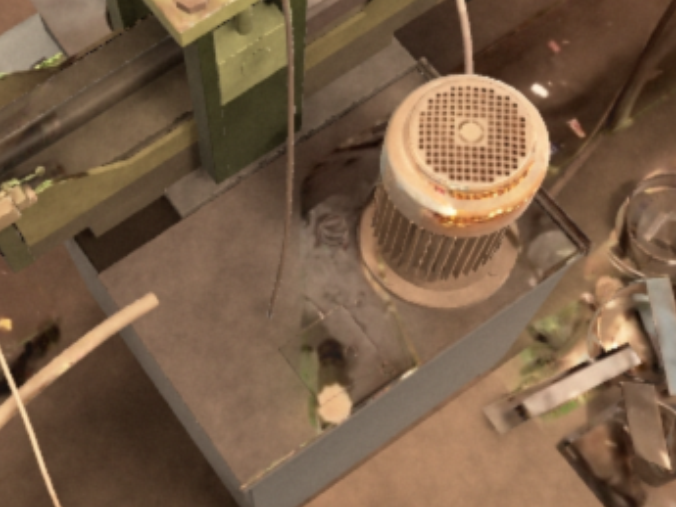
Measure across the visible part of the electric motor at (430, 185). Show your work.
Real span ≈ 19.2 cm
Endpoints: (380, 168), (520, 215)
Apparent span = sqrt((520 - 380)^2 + (215 - 168)^2) = 148 px
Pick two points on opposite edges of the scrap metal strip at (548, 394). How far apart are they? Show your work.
Real span ≈ 32.5 cm
Endpoints: (491, 421), (636, 354)
Apparent span = sqrt((636 - 491)^2 + (421 - 354)^2) = 160 px
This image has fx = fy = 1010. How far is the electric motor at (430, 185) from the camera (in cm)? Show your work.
Distance from the camera = focal length * real span / apparent span = 1010 * 19.2 / 148 = 131.0 cm
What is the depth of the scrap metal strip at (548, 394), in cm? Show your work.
Distance from the camera = focal length * real span / apparent span = 1010 * 32.5 / 160 = 205.2 cm
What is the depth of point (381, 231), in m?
1.487
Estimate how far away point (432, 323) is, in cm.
155.7
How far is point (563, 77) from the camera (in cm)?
244.9
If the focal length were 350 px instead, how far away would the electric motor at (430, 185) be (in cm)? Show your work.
Distance from the camera = focal length * real span / apparent span = 350 * 19.2 / 148 = 45.4 cm
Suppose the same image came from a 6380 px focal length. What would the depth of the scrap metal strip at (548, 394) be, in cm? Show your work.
Distance from the camera = focal length * real span / apparent span = 6380 * 32.5 / 160 = 1295.9 cm
